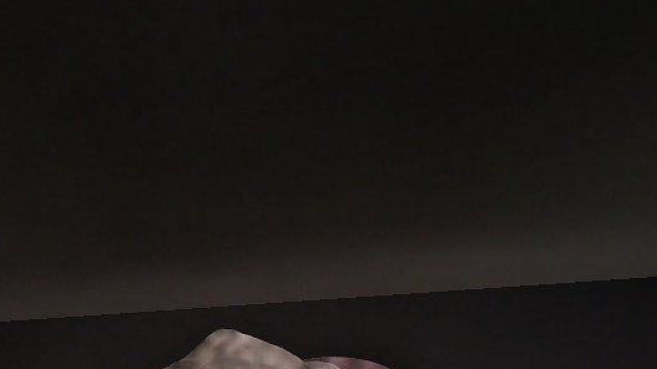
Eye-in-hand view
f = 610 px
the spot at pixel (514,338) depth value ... 13.4 centimeters.
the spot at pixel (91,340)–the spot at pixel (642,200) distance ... 11.9 centimeters.
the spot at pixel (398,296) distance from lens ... 14.1 centimeters.
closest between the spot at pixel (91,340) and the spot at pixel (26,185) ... The spot at pixel (26,185).
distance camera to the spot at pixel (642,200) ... 12.6 centimeters.
